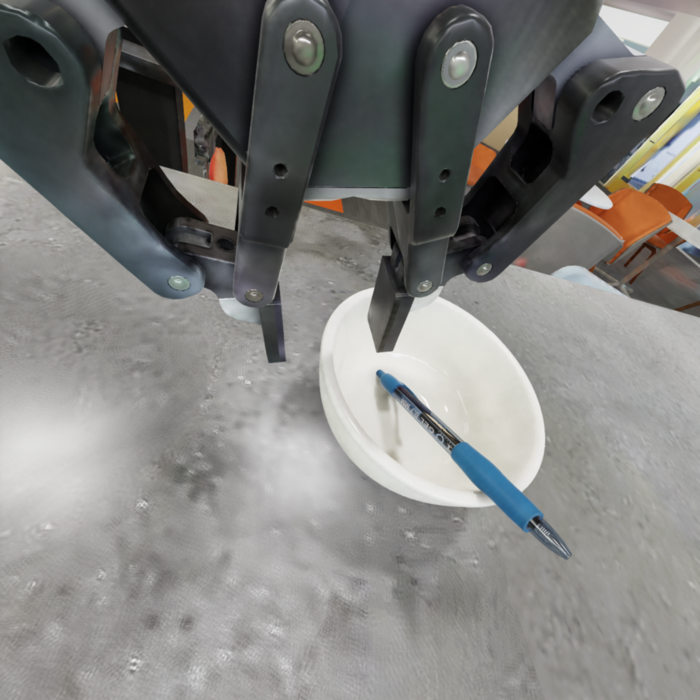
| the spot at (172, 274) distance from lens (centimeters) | 7.9 |
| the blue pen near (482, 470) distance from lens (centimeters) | 13.0 |
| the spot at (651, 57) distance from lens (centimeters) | 6.4 |
